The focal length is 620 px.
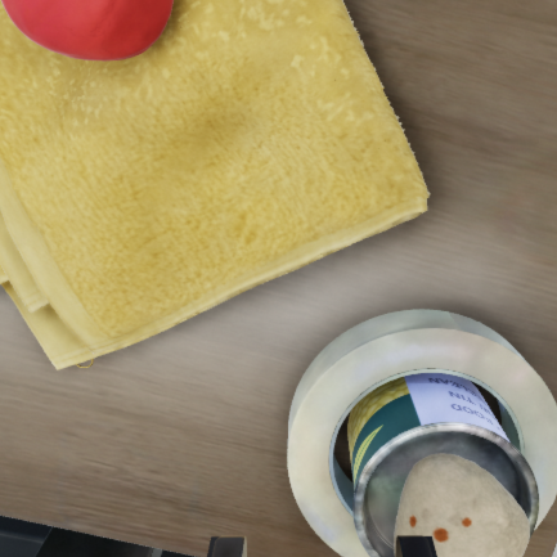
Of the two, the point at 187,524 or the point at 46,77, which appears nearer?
the point at 46,77

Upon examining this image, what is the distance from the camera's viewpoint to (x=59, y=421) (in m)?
0.29

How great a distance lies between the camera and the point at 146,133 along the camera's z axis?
0.716 ft

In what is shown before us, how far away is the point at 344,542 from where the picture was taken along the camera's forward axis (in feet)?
0.88

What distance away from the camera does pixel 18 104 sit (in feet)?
0.74

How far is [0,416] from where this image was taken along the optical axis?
286 mm

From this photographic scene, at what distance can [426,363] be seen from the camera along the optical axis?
244 mm

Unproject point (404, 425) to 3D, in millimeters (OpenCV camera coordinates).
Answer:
(46, 53, 226)

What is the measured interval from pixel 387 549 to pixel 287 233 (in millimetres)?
124

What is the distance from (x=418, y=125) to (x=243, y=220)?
80mm

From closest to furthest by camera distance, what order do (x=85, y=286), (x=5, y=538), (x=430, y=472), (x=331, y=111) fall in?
(x=430, y=472) < (x=331, y=111) < (x=85, y=286) < (x=5, y=538)

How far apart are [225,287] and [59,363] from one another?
3.21 inches

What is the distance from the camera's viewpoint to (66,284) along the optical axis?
24.9cm

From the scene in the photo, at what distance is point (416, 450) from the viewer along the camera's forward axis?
228 millimetres

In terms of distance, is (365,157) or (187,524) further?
(187,524)

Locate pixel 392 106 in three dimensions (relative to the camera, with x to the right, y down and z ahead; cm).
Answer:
(4.6, -6.9, 24.1)

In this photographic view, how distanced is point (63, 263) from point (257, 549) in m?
0.16

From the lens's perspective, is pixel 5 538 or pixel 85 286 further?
pixel 5 538

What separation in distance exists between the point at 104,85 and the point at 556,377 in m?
0.22

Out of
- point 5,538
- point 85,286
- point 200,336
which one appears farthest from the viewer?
point 5,538

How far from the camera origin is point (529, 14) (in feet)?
0.75

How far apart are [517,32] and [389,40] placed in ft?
0.17

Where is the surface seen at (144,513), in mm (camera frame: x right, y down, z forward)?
(-61, 107, 297)
